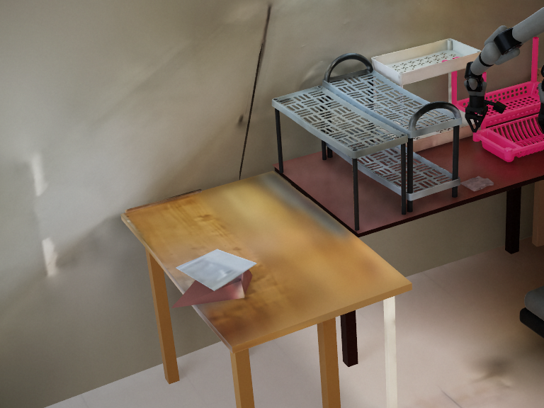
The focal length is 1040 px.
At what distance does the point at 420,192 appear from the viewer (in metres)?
3.578

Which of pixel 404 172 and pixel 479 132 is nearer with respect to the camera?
pixel 404 172

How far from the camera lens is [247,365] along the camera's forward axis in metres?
3.167

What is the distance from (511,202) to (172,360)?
1.683m

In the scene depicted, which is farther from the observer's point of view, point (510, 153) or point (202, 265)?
point (510, 153)

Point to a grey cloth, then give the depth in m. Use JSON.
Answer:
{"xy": [477, 181], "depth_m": 3.755}

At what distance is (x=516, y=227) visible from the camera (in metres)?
4.680

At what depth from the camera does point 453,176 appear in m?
3.638

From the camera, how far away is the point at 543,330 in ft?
13.230

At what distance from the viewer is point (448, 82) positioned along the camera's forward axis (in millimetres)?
4226

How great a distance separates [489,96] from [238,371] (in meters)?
1.839

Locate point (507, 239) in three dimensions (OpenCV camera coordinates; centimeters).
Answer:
(107.1, 15.9, 472.5)

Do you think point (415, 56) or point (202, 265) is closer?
point (202, 265)

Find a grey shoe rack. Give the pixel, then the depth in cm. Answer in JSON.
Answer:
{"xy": [414, 117], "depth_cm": 344.7}

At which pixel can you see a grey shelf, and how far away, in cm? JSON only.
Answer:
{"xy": [288, 112], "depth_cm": 373.4}

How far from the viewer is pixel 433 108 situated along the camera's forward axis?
11.367 ft

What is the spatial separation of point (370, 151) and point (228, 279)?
64.8 cm

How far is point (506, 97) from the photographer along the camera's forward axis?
439.4 cm

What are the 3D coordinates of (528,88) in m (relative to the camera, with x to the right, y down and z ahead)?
(1.095, -0.491, 4.432)

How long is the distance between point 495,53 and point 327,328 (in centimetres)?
114.2
